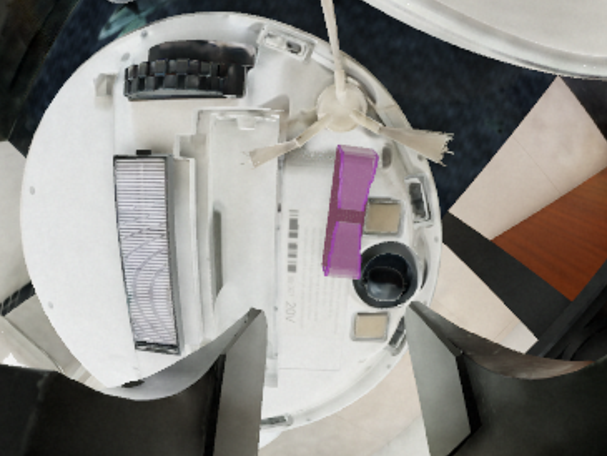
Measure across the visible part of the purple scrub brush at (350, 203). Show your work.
Real span ≈ 7.6 cm
Opposite edges: (341, 277), (358, 146)
Span in the image = sqrt((358 - 341)^2 + (277 - 146)^2) = 132 px
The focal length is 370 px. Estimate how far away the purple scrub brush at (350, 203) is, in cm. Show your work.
Depth = focal length * real span / span in the image = 370 * 7.6 / 132 = 21.3 cm
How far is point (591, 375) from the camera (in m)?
0.037
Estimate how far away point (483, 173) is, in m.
1.126
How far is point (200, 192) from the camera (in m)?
0.244
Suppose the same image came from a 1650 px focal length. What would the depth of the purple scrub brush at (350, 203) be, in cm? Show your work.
Depth = focal length * real span / span in the image = 1650 * 7.6 / 132 = 95.0 cm
